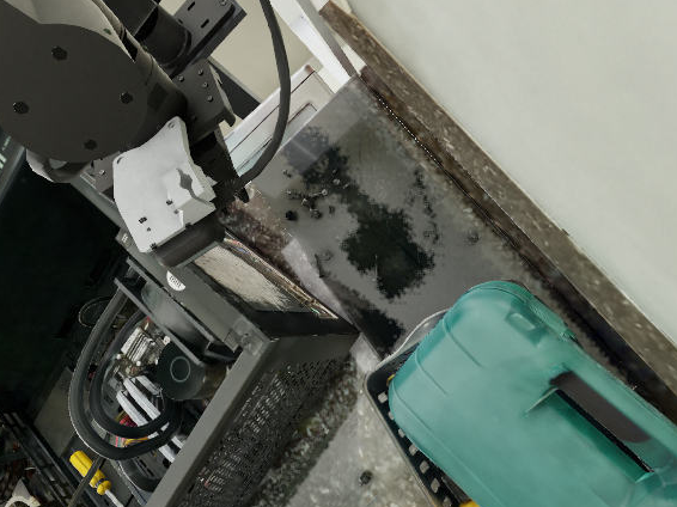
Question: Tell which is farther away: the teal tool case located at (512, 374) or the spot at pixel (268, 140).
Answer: Looks like the spot at pixel (268, 140).

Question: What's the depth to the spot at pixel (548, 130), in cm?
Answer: Close to 21.4 centimeters.

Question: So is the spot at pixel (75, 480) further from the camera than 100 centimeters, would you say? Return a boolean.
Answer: False

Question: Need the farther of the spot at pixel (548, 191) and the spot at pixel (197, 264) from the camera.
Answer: The farther one is the spot at pixel (197, 264).

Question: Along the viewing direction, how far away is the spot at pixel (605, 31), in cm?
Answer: 12.3 centimeters, roughly.

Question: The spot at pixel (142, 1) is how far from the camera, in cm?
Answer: Somewhere near 51.7 centimeters.

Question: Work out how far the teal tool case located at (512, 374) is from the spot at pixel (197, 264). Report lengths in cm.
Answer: ~24.7 centimeters

